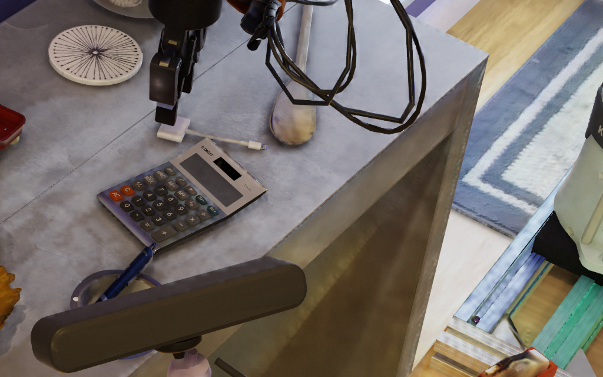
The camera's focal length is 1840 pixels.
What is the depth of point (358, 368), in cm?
247.6
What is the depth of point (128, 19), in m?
2.11
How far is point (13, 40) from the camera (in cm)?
204.7
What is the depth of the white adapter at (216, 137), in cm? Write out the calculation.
Actual size: about 10.8 cm
Opposite edges: (161, 124), (260, 149)
Size in the image = sqrt((260 - 161)^2 + (149 - 124)^2) = 102 px
Depth = focal length * actual size / size in the image = 1840 * 10.8 / 102 = 194.8 cm
